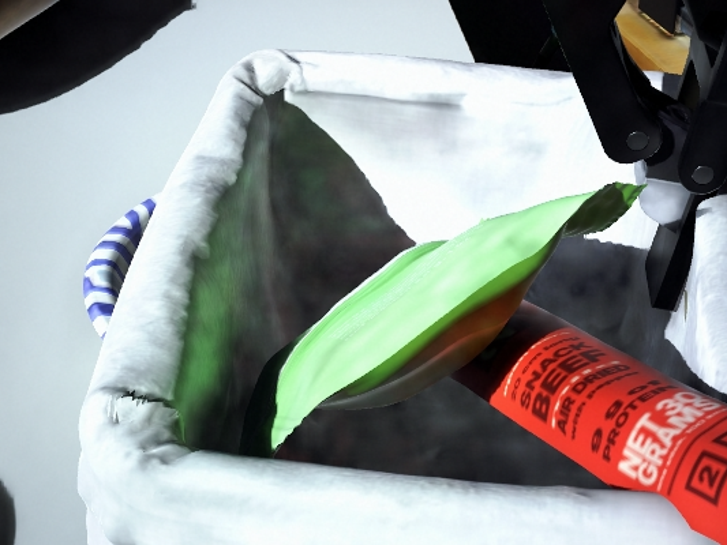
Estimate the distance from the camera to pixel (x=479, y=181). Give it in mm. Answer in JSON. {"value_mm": 409}
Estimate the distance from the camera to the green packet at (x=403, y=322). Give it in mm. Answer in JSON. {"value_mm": 283}
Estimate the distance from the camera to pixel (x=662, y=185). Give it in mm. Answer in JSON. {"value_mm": 341}
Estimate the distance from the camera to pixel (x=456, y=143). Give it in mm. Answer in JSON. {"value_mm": 404}
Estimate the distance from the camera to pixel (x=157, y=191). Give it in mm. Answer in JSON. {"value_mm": 642}
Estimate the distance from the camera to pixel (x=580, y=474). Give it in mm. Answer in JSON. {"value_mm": 362}
